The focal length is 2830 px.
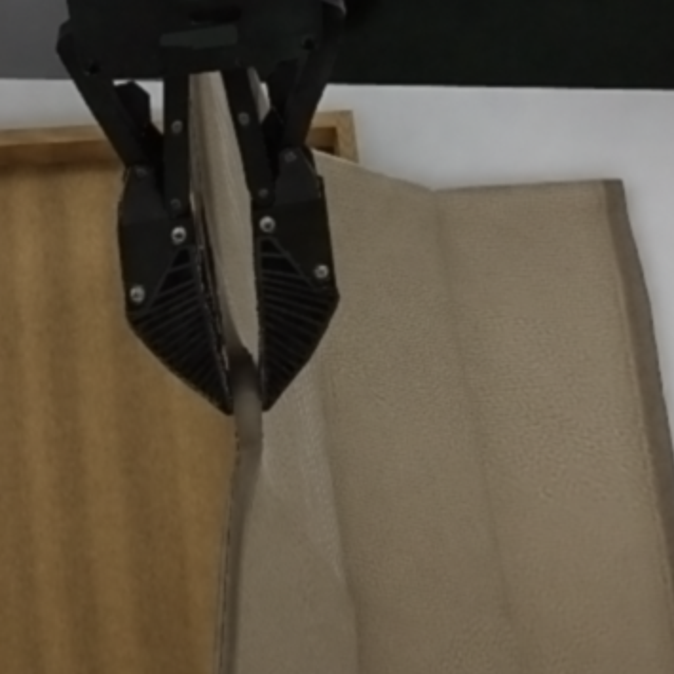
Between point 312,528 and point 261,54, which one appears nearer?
point 261,54

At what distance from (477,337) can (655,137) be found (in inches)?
5.41

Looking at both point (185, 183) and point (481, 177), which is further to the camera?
point (481, 177)

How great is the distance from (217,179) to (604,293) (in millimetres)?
265

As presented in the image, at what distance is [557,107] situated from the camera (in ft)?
4.241

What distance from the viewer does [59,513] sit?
117.5 cm

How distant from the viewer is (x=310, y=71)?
0.913 meters

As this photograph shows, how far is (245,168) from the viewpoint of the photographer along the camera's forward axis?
92.0cm

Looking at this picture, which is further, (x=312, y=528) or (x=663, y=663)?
(x=663, y=663)

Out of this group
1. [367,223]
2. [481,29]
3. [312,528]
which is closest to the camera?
[312,528]

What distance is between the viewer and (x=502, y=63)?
1.844 meters

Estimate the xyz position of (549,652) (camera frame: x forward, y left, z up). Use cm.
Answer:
(116.5, -8.8, -13.0)

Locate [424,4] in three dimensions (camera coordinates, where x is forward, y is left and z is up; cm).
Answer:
(186.0, -5.7, 21.9)

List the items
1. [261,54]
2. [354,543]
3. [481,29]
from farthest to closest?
[481,29] → [354,543] → [261,54]

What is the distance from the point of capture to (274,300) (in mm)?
944

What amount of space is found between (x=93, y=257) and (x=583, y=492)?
23.6cm

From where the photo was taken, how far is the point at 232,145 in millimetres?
1076

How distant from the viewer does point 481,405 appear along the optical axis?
47.84 inches

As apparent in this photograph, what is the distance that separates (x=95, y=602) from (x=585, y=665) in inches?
7.99

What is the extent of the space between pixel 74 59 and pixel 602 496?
38.5 cm

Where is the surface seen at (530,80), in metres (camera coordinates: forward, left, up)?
(1.839, -0.126, 0.167)

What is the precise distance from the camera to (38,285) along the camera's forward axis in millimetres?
1223

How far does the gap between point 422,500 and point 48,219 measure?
0.697 ft
